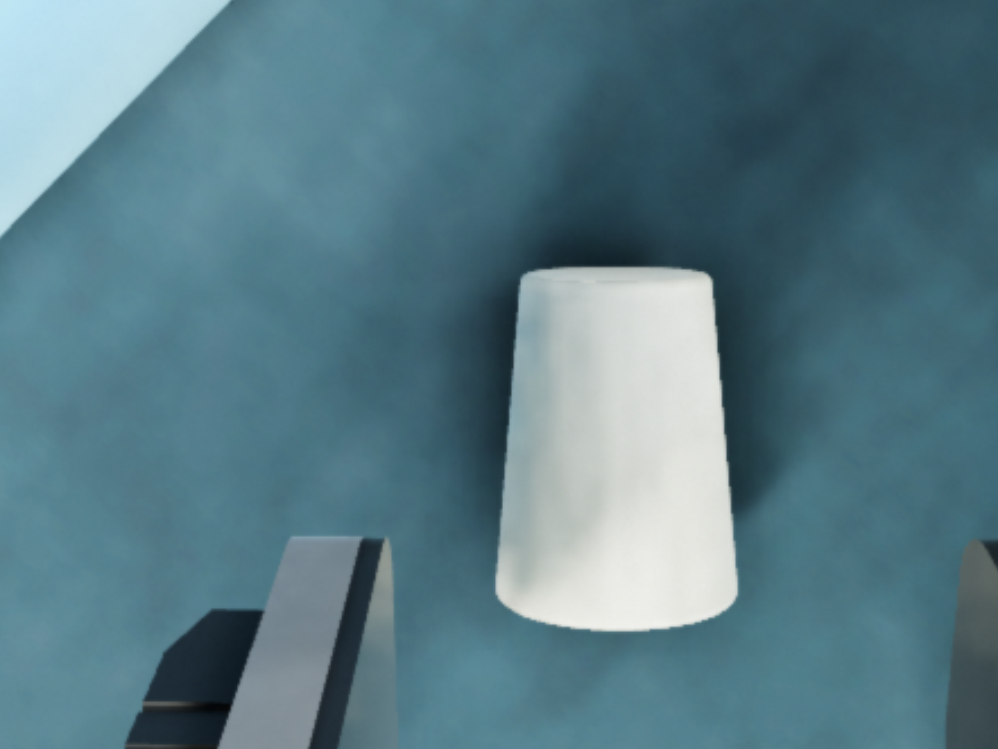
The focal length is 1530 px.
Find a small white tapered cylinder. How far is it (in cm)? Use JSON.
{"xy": [646, 480], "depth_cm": 12.0}
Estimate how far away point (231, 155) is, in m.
0.14
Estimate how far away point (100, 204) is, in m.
0.14
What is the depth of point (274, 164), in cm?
13.5
